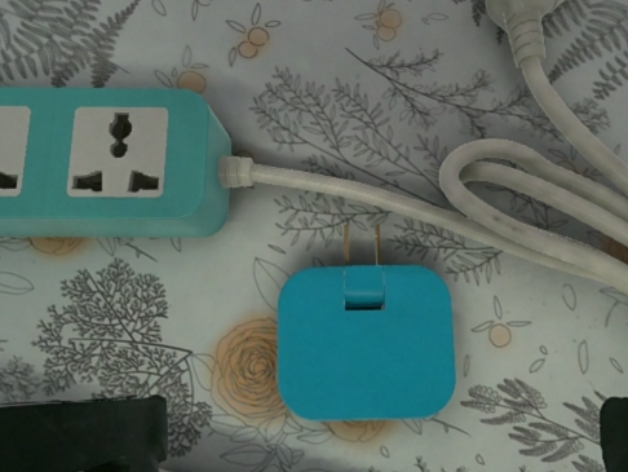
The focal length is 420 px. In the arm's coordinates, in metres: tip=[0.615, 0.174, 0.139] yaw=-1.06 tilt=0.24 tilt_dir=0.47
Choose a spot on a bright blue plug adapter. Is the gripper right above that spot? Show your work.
Bright blue plug adapter: at (313, 347)
Spot straight below the gripper: (363, 382)
Error right in the image ≈ -0.018 m
Error up in the image ≈ 0.012 m
Image right, in the arm's axes = (cos(yaw), sin(yaw)) = (cos(-1.06), sin(-1.06)) = (0.489, -0.872)
Image up, in the arm's axes = (-sin(yaw), cos(yaw)) = (0.872, 0.489)
Move = error right × image right + error up × image up = -0.018 × (0.489, -0.872) + 0.012 × (0.872, 0.489) = (0.002, 0.022) m
New position = tip + move = (0.615, 0.174) + (0.002, 0.022) = (0.617, 0.196) m
Length of the move = √(0.002² + 0.022²) = 0.022 m
Lined up (within 0.02 m)? 0.022 ≥ 0.02, so no
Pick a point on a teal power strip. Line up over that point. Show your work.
Teal power strip: at (3, 168)
Spot straight below the gripper: (363, 382)
Error right in the image ≈ -0.128 m
Error up in the image ≈ 0.075 m
Image right, in the arm's axes = (cos(yaw), sin(yaw)) = (cos(-1.06), sin(-1.06)) = (0.489, -0.872)
Image up, in the arm's axes = (-sin(yaw), cos(yaw)) = (0.872, 0.489)
Move = error right × image right + error up × image up = -0.128 × (0.489, -0.872) + 0.075 × (0.872, 0.489) = (0.003, 0.148) m
New position = tip + move = (0.615, 0.174) + (0.003, 0.148) = (0.618, 0.322) m
Length of the move = √(0.003² + 0.148²) = 0.148 m
Lined up already (within 0.02 m)? 0.148 ≥ 0.02, so no
